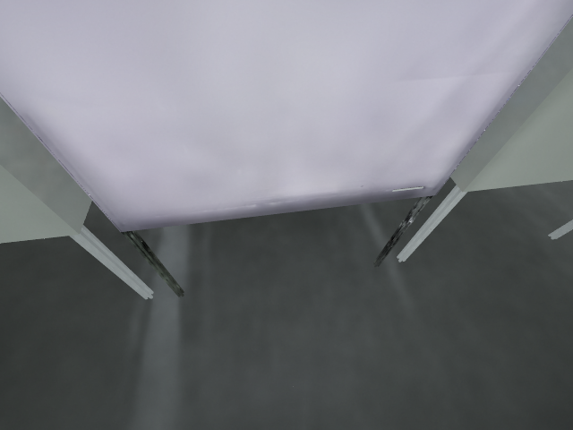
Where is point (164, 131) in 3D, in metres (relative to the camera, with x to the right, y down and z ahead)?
(-0.302, -0.207, 0.621)

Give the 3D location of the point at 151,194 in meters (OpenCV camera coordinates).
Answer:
(-0.418, -0.062, 0.781)

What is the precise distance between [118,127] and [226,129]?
247mm

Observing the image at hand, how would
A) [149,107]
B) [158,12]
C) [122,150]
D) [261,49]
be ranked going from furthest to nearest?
[122,150] → [149,107] → [261,49] → [158,12]

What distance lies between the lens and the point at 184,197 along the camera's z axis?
2.678 ft

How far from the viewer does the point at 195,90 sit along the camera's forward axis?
55.9 centimetres

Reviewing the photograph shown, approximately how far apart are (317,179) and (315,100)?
28.6 cm

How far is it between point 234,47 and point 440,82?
52.6 cm

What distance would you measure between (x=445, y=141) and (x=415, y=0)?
0.458 m

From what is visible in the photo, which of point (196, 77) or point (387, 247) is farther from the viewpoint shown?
point (387, 247)

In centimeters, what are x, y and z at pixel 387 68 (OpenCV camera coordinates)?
(23.9, -34.7, 59.7)

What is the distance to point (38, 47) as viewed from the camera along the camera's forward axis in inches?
17.77

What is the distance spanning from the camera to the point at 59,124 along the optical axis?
0.563 meters

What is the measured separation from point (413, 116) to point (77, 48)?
79.0 cm

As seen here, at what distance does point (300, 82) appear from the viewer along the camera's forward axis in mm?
587

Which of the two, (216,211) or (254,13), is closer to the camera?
(254,13)

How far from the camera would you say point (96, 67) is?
19.33 inches

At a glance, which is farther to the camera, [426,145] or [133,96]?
[426,145]

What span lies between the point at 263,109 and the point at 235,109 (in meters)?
0.068

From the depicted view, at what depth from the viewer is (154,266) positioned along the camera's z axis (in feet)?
3.733

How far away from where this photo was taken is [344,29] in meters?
0.515

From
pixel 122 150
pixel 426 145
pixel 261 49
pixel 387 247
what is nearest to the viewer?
pixel 261 49

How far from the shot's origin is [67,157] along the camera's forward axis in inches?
24.82
